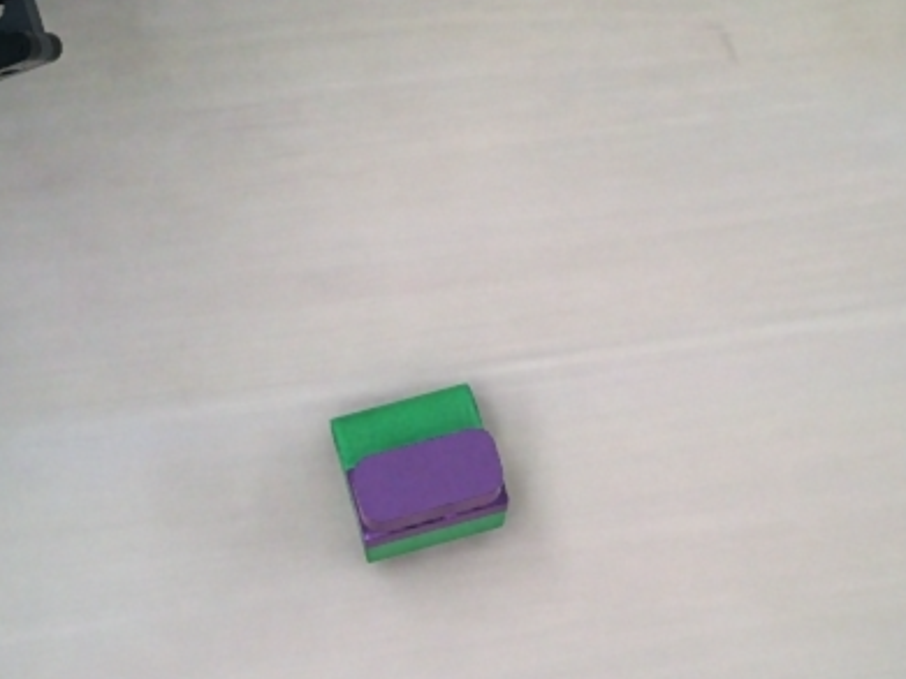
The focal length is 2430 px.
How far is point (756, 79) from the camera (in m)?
1.127
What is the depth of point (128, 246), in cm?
108.9
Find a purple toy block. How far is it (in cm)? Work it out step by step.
Position in the image: (404, 506)
Edges: (354, 505), (501, 465)
Size in the image = sqrt((501 - 354)^2 + (505 - 465)^2) = 152 px
True size: about 6.5 cm
Depth = focal length * true size / size in the image = 2430 * 6.5 / 152 = 103.9 cm
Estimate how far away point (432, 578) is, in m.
1.064
